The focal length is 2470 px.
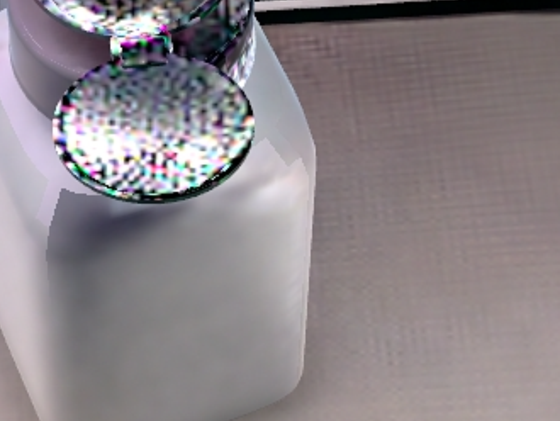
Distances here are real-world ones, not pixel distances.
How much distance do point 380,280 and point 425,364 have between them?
23mm

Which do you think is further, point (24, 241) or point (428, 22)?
point (428, 22)

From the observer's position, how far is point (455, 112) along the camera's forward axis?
0.575 m

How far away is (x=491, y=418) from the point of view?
52.9 centimetres

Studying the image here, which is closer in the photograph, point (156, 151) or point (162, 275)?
point (156, 151)

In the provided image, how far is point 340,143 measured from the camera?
0.569 m

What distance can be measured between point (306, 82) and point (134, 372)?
0.112 metres

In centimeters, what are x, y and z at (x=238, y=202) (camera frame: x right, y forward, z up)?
(-0.8, 45.9, 0.1)

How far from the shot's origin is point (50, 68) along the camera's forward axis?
43.4cm

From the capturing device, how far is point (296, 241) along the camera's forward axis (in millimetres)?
480

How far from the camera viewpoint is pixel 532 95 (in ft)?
1.897

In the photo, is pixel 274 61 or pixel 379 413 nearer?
pixel 274 61

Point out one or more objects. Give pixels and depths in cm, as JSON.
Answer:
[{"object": "white bottle", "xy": [175, 196], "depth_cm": 40.0}]

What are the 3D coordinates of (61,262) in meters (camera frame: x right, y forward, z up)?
(-0.040, 0.454, -0.010)

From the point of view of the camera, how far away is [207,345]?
0.496 metres

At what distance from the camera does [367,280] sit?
54.8 centimetres
